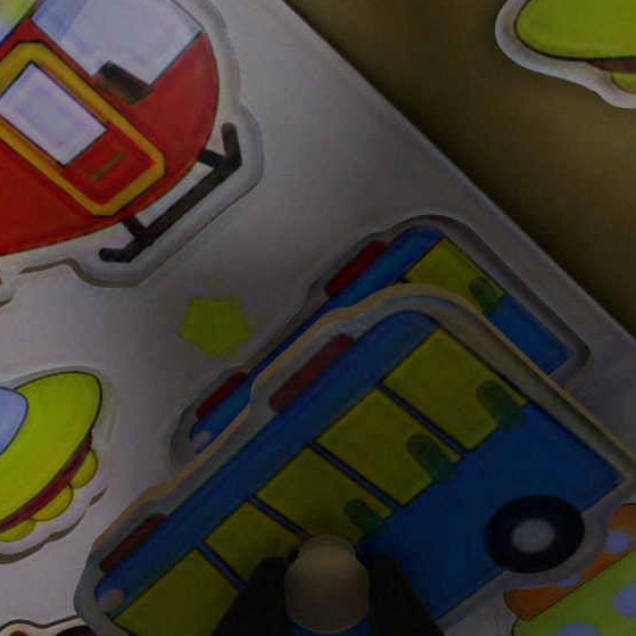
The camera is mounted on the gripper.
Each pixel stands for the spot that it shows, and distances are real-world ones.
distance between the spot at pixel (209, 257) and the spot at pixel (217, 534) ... 49 mm
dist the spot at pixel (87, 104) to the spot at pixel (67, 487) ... 78 mm
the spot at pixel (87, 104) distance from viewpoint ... 130 mm
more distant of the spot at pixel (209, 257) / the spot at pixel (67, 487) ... The spot at pixel (67, 487)
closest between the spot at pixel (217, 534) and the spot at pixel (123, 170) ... The spot at pixel (217, 534)
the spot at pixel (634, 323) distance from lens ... 147 mm
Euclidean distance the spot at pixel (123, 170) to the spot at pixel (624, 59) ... 83 mm
